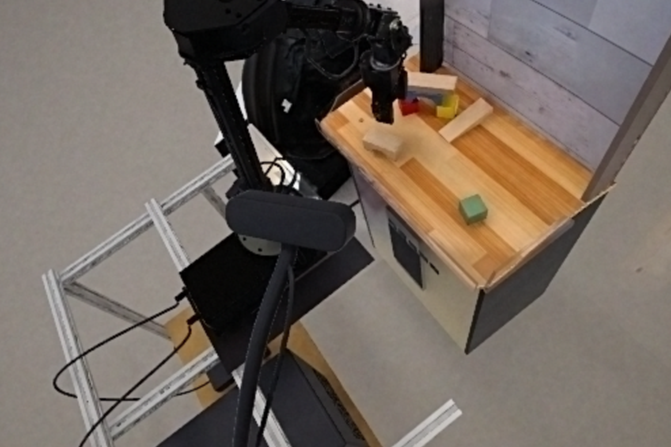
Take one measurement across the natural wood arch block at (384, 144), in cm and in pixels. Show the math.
Actual span ≈ 6.7 cm
Opposite edges: (364, 136), (401, 151)
Apparent span = √((401 - 364)² + (151 - 136)²) = 40 px
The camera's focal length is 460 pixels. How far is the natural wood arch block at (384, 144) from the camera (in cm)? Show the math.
Depth = focal length × actual span / apparent span = 460 × 6.7 / 40 = 77.0 cm
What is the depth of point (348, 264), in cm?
65.6
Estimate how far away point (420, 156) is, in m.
0.767
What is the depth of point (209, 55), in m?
0.382
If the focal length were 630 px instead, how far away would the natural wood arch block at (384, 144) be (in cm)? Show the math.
Depth = focal length × actual span / apparent span = 630 × 6.7 / 40 = 105.5 cm
